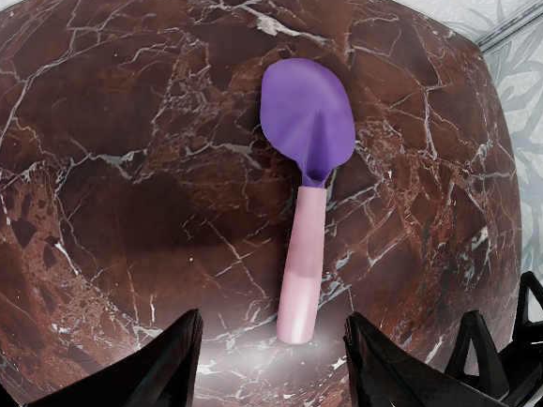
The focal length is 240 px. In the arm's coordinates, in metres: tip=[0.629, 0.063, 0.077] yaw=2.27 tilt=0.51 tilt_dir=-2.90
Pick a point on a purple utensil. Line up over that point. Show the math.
Purple utensil: at (314, 129)
Where the gripper would land: (249, 285)
Offset right in the picture ≈ 0.035 m
Offset up in the picture ≈ 0.101 m
Picture right, in the arm's axes = (cos(yaw), sin(yaw)) = (cos(2.27), sin(2.27)) = (-0.644, 0.765)
Picture up, in the arm's axes = (-sin(yaw), cos(yaw)) = (-0.765, -0.644)
Move = offset right × picture right + offset up × picture up = 0.035 × (-0.644, 0.765) + 0.101 × (-0.765, -0.644) = (-0.100, -0.038) m
Target = tip + move = (0.629, 0.063) + (-0.100, -0.038) = (0.529, 0.025) m
Distance to move = √((-0.100)² + (-0.038)²) = 0.107 m
Lined up already (within 0.02 m)? 0.107 ≥ 0.02, so no
